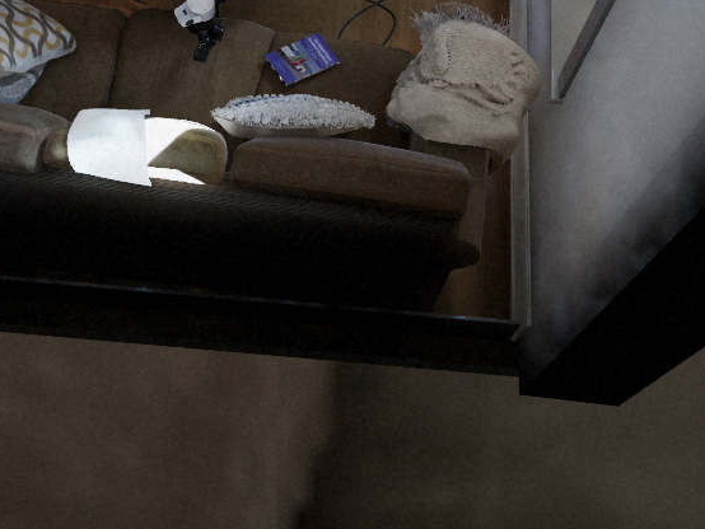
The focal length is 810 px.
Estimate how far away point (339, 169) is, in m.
2.310
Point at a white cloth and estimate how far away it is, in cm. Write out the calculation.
Position in the image: (111, 158)
Endpoints: (67, 147), (146, 147)
Size in the image = 146 - 67 = 79 px
Real size: about 22.9 cm
Distance = focal length * real size / size in the image = 810 * 22.9 / 79 = 234.8 cm
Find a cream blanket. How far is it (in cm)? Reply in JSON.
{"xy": [463, 104], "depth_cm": 254.7}
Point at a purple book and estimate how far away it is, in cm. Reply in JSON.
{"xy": [303, 59], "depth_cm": 294.1}
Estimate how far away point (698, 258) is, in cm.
186.4
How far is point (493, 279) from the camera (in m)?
3.121
